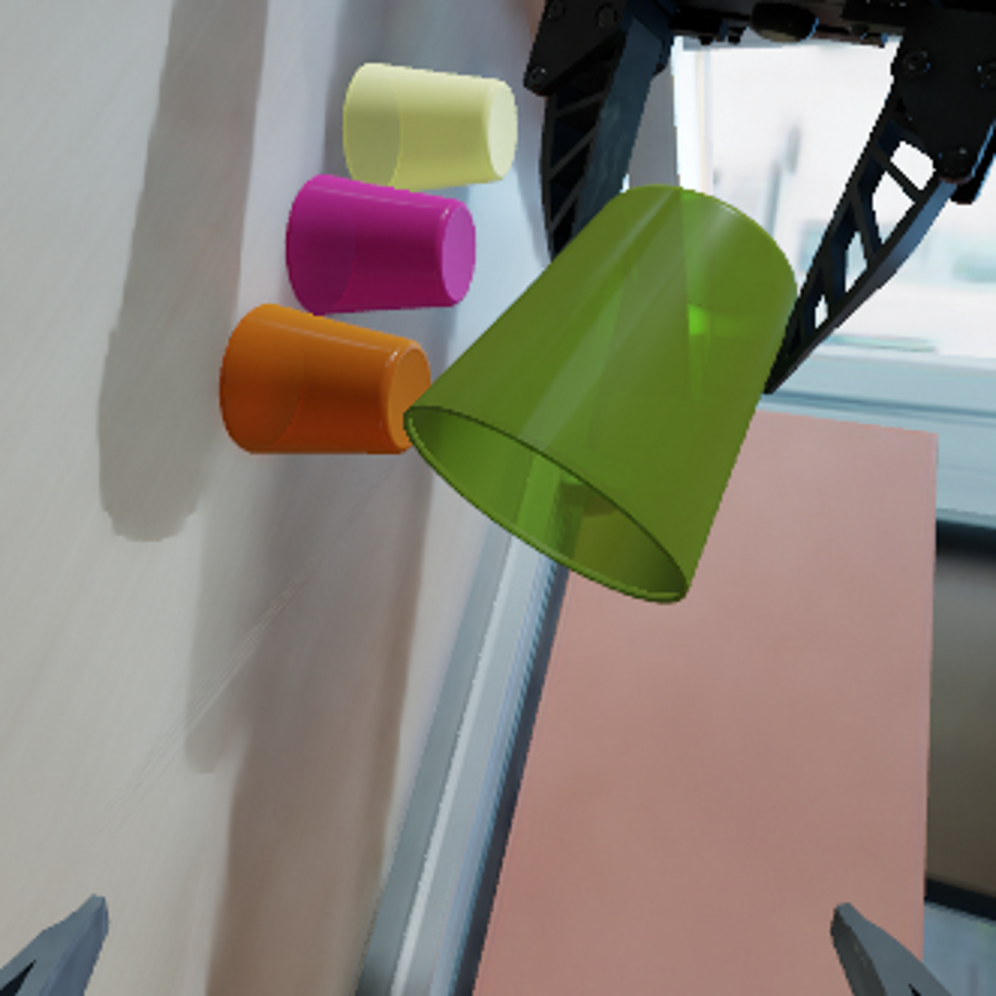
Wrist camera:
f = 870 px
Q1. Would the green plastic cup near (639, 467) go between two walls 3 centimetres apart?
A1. no

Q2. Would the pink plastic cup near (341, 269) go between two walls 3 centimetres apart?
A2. no

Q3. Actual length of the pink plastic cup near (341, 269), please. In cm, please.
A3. roughly 9.9 centimetres

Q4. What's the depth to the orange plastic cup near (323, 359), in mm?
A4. roughly 397 millimetres

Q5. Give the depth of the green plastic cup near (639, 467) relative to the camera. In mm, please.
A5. roughly 172 millimetres

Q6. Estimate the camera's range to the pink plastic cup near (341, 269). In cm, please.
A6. roughly 44.0 centimetres

